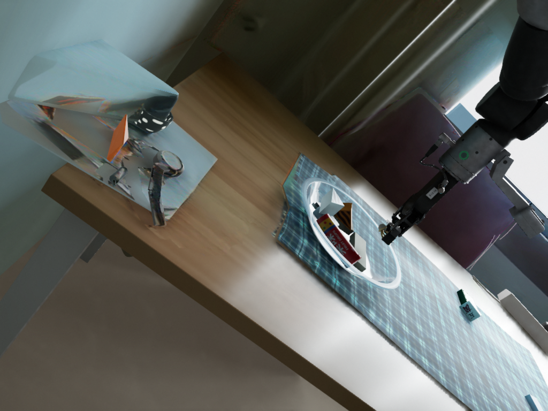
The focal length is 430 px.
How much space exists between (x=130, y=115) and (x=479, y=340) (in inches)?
31.22

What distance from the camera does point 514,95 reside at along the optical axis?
54.2cm

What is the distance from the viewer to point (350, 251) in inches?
25.90

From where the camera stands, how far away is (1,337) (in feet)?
1.83

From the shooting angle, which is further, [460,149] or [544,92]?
[460,149]

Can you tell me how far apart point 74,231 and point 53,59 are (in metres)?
0.17

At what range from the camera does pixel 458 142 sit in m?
0.64

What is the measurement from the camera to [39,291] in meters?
0.51

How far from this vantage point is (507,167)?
62.3 cm

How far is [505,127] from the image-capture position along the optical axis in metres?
0.60

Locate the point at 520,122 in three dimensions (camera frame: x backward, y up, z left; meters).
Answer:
(-0.581, 0.113, -0.336)

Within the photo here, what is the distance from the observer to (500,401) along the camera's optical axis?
74.1cm

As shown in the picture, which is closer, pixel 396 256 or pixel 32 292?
pixel 32 292

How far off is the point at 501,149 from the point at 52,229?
23.55 inches

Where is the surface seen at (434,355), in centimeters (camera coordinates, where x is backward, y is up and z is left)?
(-68.5, -24.0, -25.7)

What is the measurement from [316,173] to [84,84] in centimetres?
51.1

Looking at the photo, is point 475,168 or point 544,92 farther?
point 475,168
